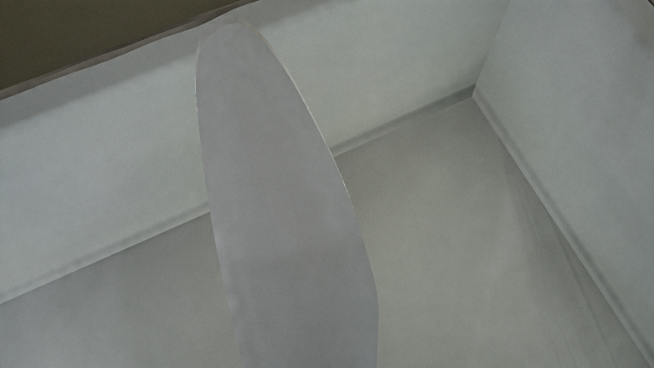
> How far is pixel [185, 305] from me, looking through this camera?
~28.7 centimetres
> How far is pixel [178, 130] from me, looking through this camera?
~24.2 centimetres
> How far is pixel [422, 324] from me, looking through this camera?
~28.7 centimetres
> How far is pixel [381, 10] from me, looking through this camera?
~23.7 centimetres
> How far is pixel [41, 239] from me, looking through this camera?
~26.4 centimetres
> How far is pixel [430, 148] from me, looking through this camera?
~31.9 centimetres
